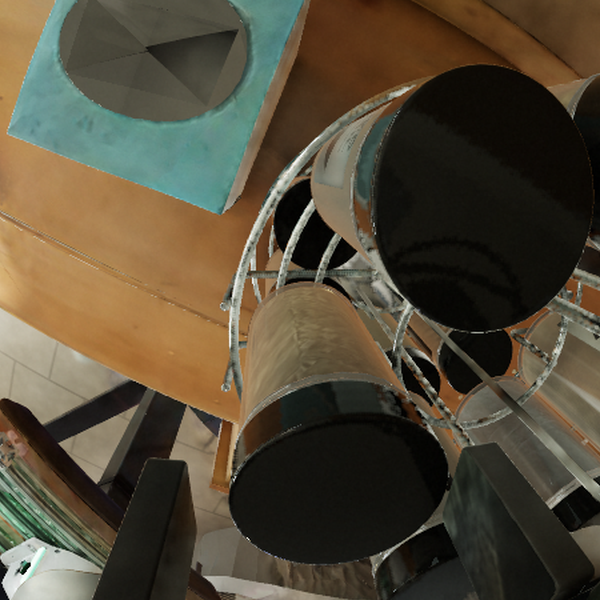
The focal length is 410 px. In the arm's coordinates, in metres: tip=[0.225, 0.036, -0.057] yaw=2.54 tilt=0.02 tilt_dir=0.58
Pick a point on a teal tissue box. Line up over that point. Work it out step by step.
Teal tissue box: at (134, 82)
Where the gripper would land: (319, 448)
Gap right in the image ≈ -0.067 m
Gap up in the image ≈ 0.096 m
Image right, in the arm's axes = (cos(yaw), sin(yaw)) = (cos(2.54), sin(2.54)) = (-0.824, 0.566)
Image up, in the arm's axes = (-sin(yaw), cos(yaw)) = (-0.566, -0.824)
Move = gap right × image right + gap up × image up = -0.067 × (-0.824, 0.566) + 0.096 × (-0.566, -0.824) = (0.001, -0.117) m
Target = tip + move = (0.225, 0.036) + (0.001, -0.117) = (0.226, -0.081) m
Distance to move = √(0.001² + (-0.117)²) = 0.117 m
Lined up to begin with (within 0.02 m)? 0.117 ≥ 0.02, so no
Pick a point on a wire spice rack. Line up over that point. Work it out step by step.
Wire spice rack: at (371, 291)
Where the gripper would land: (319, 448)
Gap right in the image ≈ 0.064 m
Gap up in the image ≈ -0.030 m, ignoring height (the point only appears above the landing spot because of the viewpoint)
Image right, in the arm's axes = (cos(yaw), sin(yaw)) = (cos(2.54), sin(2.54)) = (-0.824, 0.566)
Image up, in the arm's axes = (-sin(yaw), cos(yaw)) = (-0.566, -0.824)
Move = gap right × image right + gap up × image up = 0.064 × (-0.824, 0.566) + (-0.030) × (-0.566, -0.824) = (-0.036, 0.061) m
Target = tip + move = (0.225, 0.036) + (-0.036, 0.061) = (0.189, 0.097) m
Distance to move = √((-0.036)² + 0.061²) = 0.071 m
Lined up to begin with (within 0.02 m)? 0.071 ≥ 0.02, so no
